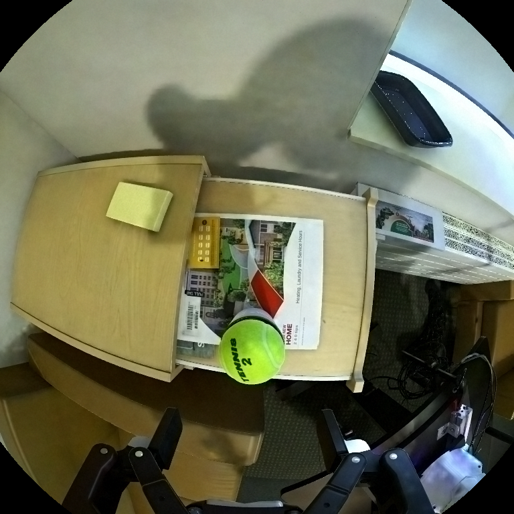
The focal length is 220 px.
Input: Find the gripper displacement, left-right and up-down in the camera view, that aligns it with the tennis ball @ (251,347). Use centimeters.
Output: 0.1 cm to the right / 2.0 cm up
Input: Is the pale yellow block @ (150,201) to your left, gripper-wise? Answer yes or no.
Output: yes
Input: Euclidean distance, fingertips → the grey-green document @ (203,349)? Use centimeters.
Output: about 24.1 cm
Input: Along the gripper's pointing direction, how far is the fingertip plane from the tennis ball @ (251,347)? Use centimeters.
Output: about 5.7 cm
Input: up/down in my cam frame to face the yellow card @ (200,249)
Output: up
Input: How far is it from the fingertips to pixel (270,333)? Use centimeters.
Output: about 8.0 cm
Input: From the wrist camera view, is the yellow card @ (200,249) on the gripper's left side? Answer yes or no.
Output: yes
